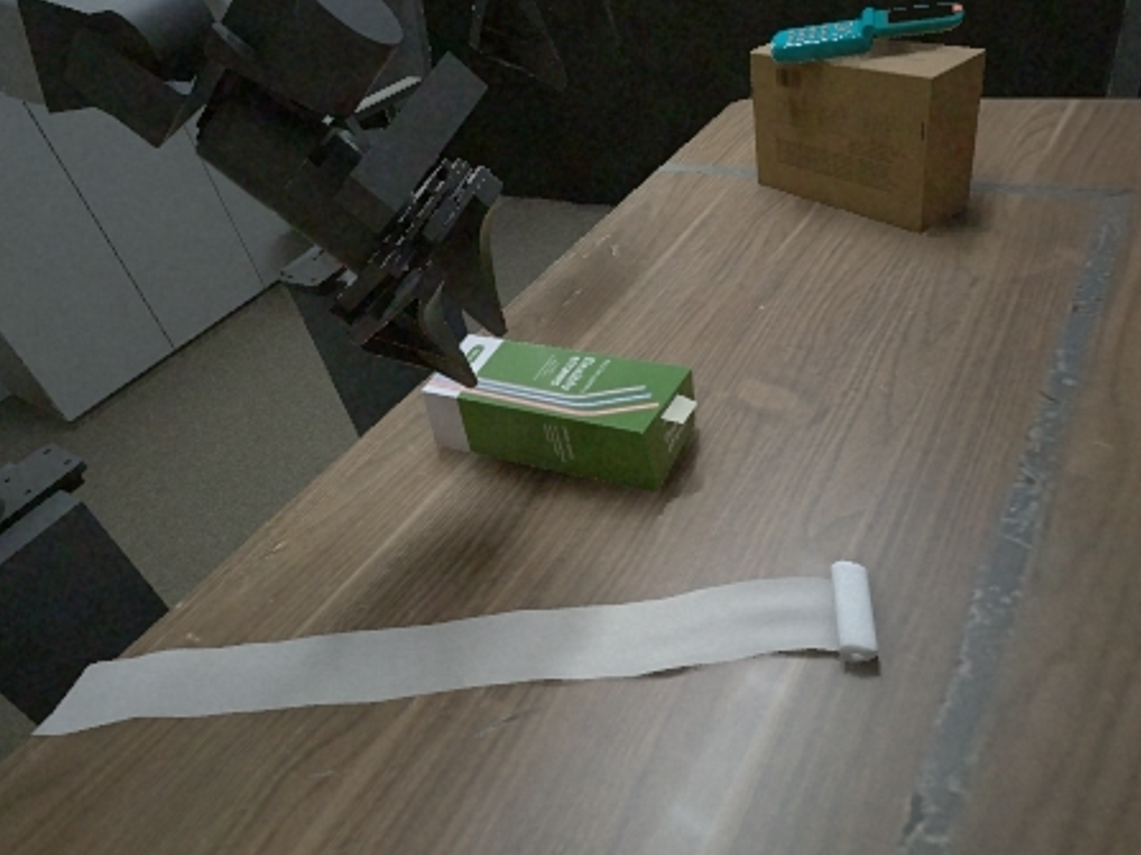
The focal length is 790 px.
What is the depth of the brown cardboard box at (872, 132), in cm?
74.4
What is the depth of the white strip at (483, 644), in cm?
48.7
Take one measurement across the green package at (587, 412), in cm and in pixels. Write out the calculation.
Real size ≈ 19.6 cm
Opposite edges: (429, 381), (688, 433)
Size in the image = √((688 - 429)² + (433 - 381)²) = 264 px
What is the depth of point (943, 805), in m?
0.350
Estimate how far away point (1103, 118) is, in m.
0.800
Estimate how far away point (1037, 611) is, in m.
0.410
